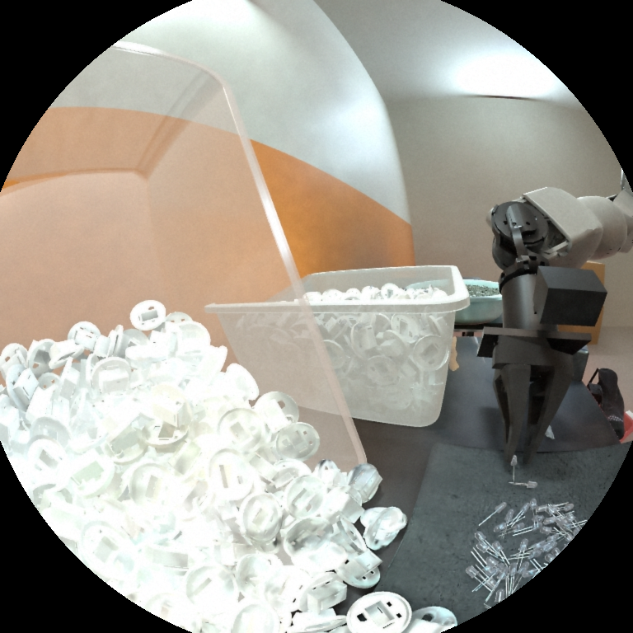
Find the depth of the point at (400, 494). Use centimeters. Digits only.

14.1

What's the camera's distance to the point at (343, 535) (centimeters)? Digits only.

9.4

how far is the point at (541, 428) from the point at (346, 578) in real life
Use centimeters. Digits only.

16.5

